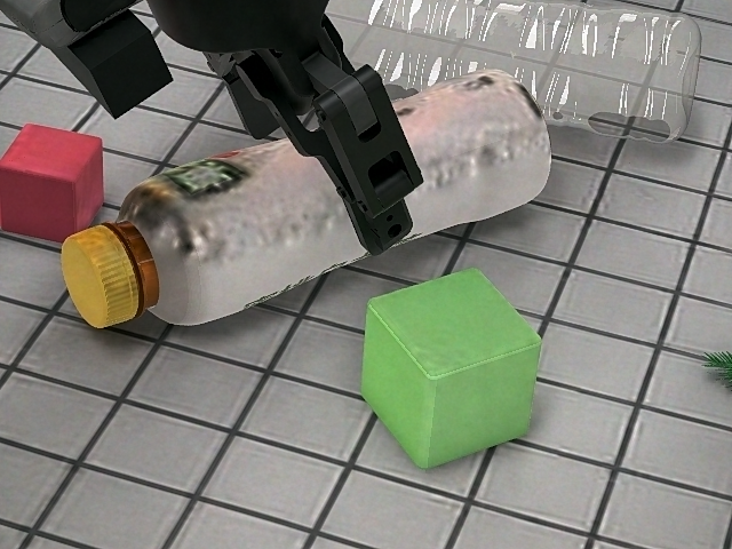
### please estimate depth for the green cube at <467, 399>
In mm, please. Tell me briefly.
735 mm from the camera.

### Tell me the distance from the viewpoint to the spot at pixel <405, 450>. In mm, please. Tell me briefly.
I'd say 754 mm.

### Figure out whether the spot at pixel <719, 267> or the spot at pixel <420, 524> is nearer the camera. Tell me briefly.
Looks like the spot at pixel <420, 524>.

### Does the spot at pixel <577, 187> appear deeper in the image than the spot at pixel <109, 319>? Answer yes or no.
yes

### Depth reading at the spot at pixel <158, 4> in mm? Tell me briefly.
714 mm from the camera.

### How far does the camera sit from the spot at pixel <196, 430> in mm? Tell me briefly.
Estimated at 758 mm.

